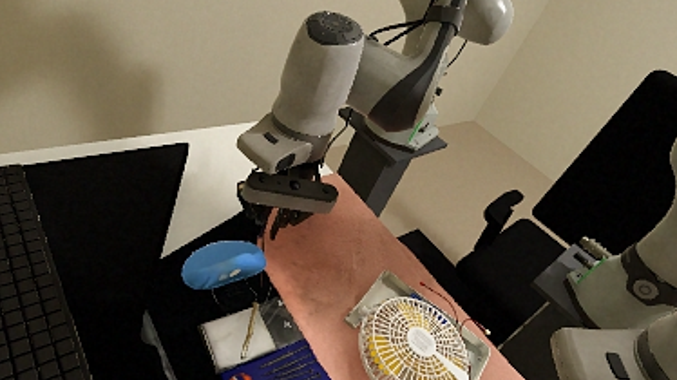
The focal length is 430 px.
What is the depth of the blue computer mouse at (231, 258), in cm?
65.8
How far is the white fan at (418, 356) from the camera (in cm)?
58.6
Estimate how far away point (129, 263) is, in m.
0.620
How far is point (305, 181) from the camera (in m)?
0.557
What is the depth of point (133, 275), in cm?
60.7
